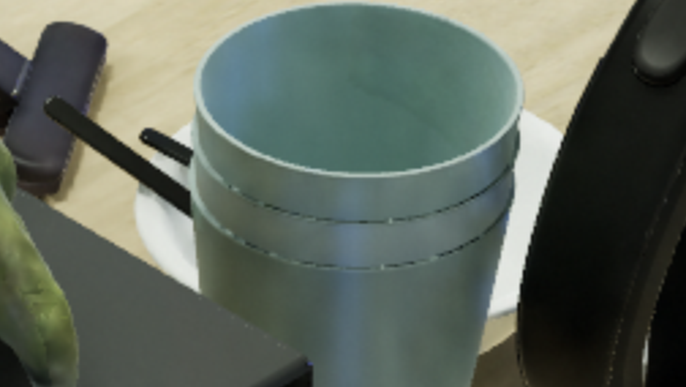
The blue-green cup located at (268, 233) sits 1.42 metres from the camera.
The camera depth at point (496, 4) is 1.78 metres.
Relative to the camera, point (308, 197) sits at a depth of 1.41 metres.
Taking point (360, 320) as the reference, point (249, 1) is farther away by 0.34 metres.
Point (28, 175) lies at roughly 1.67 metres from the camera.
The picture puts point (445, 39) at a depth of 1.47 metres.
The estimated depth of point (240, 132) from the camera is 1.48 metres.
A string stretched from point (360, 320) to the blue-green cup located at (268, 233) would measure 0.04 metres.
